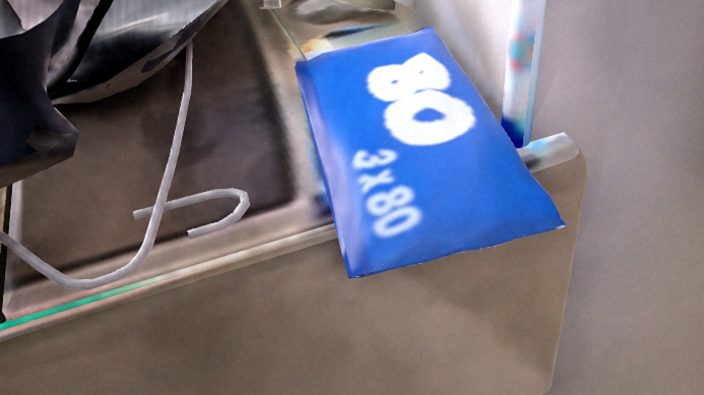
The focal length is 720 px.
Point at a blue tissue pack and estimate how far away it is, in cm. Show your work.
Pixel: (378, 168)
Opposite edges: (321, 172), (501, 125)
Apparent span = √((501 - 321)² + (172 - 125)²) = 186 px
Physical span ≈ 6.4 cm
Distance = focal length · physical span / apparent span = 720 · 6.4 / 186 = 24.8 cm
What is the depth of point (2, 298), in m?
0.23
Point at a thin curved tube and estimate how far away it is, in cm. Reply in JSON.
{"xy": [168, 175], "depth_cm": 24.7}
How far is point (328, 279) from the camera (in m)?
0.24
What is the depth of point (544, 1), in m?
0.24
